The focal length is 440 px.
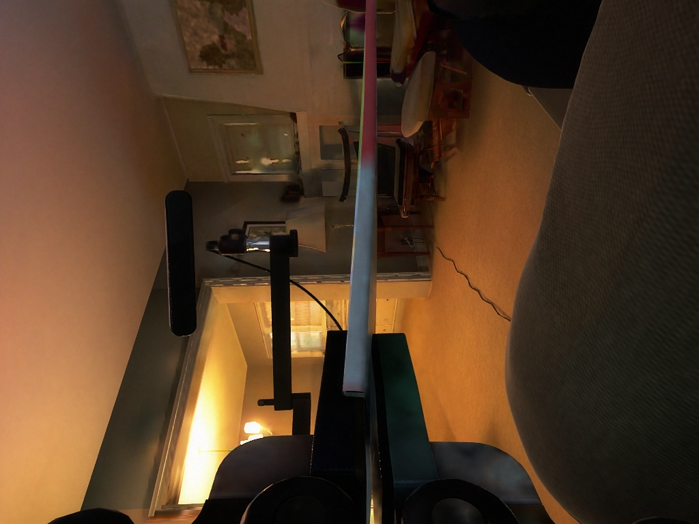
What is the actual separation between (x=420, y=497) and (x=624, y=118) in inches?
9.64

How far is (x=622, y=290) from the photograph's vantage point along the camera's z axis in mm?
223

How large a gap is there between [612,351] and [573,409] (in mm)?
62

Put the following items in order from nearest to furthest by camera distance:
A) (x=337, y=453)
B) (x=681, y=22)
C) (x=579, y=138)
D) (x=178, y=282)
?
(x=337, y=453) → (x=681, y=22) → (x=579, y=138) → (x=178, y=282)

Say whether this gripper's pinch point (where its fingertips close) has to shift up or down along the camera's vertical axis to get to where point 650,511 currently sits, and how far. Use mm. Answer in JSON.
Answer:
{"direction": "down", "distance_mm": 129}

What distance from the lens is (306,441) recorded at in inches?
2.43

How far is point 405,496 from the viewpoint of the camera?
0.053m

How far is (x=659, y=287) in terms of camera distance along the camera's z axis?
0.662 feet

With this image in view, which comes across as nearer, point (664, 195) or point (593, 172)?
point (664, 195)

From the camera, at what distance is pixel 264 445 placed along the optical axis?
0.060 meters

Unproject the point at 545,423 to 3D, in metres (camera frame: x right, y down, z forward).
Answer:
(0.142, 0.117, 0.323)

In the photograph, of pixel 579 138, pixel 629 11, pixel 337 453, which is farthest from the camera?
pixel 579 138

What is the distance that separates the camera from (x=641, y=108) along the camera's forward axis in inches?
8.30

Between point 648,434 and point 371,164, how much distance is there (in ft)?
0.785

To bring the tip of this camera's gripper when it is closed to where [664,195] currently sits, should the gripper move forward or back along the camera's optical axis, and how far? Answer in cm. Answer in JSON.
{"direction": "forward", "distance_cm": 9.9}

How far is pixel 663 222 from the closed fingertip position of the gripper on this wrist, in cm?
17.2

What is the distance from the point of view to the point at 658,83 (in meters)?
0.197

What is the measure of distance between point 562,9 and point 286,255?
379 mm

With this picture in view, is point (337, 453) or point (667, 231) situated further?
point (667, 231)

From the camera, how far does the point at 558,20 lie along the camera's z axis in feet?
1.026

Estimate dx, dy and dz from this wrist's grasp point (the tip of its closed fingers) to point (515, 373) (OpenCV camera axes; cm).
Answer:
(13.1, 6.8, 27.0)

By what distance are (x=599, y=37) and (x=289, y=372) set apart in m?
0.493

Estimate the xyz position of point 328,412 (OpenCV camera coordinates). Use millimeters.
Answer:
(-3, 21, 62)

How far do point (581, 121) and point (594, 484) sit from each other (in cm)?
23.9

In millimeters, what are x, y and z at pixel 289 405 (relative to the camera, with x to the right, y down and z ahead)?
(-83, 197, 608)

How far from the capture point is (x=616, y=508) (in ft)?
0.954

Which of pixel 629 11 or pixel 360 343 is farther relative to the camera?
pixel 629 11
